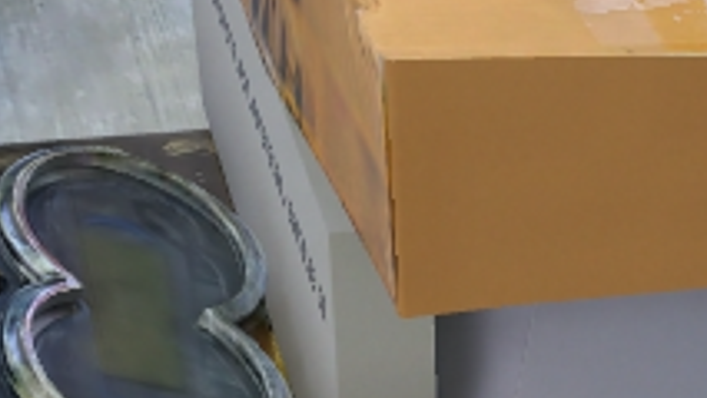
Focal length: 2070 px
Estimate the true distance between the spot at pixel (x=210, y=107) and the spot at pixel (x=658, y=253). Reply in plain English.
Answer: The segment joining the spot at pixel (x=210, y=107) and the spot at pixel (x=658, y=253) has a length of 15.5 inches.
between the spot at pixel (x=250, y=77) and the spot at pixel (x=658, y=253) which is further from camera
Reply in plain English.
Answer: Between the spot at pixel (x=250, y=77) and the spot at pixel (x=658, y=253), the more distant from the lens is the spot at pixel (x=250, y=77).
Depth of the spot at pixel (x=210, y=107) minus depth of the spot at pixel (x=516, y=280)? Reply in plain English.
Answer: The distance from the camera to the spot at pixel (x=210, y=107) exceeds that to the spot at pixel (x=516, y=280) by 13.8 inches.
